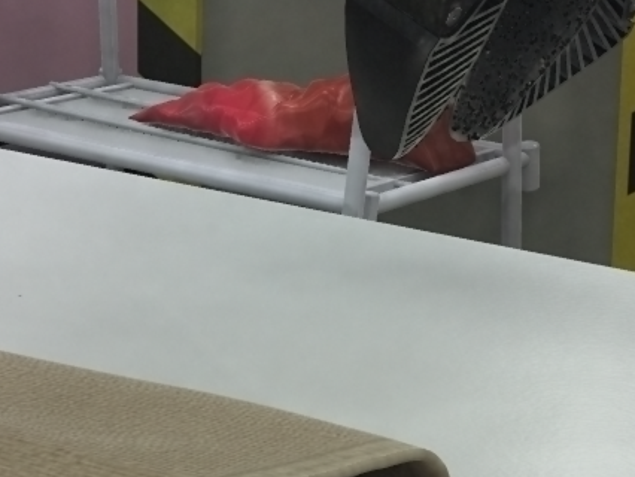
Query: Could you check which is nearer to the camera, pixel <127, 187> or the red bag near <321, 109>?
Options: the red bag near <321, 109> | pixel <127, 187>
Result: pixel <127, 187>
Query: Could you check which is nearer to the camera, pixel <269, 443> or pixel <334, 181>?
Options: pixel <269, 443> | pixel <334, 181>
Result: pixel <269, 443>
Query: Could you check which is nearer to the camera, pixel <421, 336> or pixel <48, 389>?
Options: pixel <48, 389> | pixel <421, 336>
Result: pixel <48, 389>
